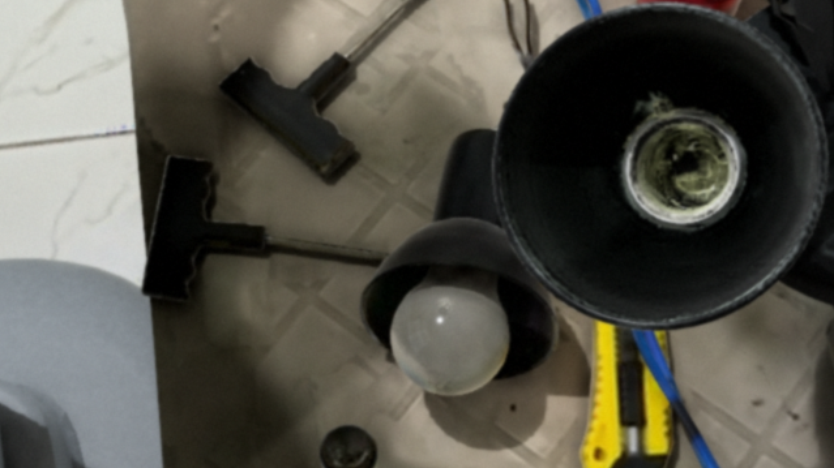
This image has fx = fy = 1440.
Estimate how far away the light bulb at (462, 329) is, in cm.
69.6
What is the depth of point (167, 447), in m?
0.755
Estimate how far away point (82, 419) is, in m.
1.265
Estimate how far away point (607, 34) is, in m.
0.452
